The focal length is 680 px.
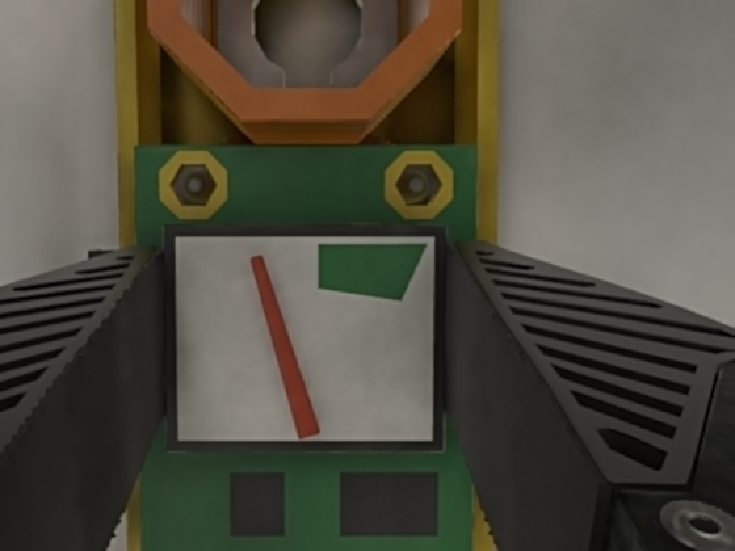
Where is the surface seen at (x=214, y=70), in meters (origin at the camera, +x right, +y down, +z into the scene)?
(-0.025, -0.034, 0.110)

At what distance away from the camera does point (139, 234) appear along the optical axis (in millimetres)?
118

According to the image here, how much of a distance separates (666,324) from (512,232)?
0.254 ft

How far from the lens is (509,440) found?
0.075m

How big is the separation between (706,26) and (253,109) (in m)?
0.108

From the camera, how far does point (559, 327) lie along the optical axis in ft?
0.253

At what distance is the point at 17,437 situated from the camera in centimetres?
5.4

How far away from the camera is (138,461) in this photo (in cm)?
9.1

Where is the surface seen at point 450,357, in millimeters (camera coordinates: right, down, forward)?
(13, 13, 105)

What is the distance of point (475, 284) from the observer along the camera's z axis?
90mm

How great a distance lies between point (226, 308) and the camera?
104mm

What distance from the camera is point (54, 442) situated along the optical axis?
0.202 ft

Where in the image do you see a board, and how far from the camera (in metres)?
[253,371], 0.105 metres

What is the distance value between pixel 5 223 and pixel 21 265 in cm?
1.0

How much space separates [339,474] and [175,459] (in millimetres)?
30

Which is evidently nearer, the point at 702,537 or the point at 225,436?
the point at 702,537

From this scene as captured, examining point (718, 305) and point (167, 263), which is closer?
point (167, 263)

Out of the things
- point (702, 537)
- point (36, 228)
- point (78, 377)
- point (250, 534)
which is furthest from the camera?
point (36, 228)
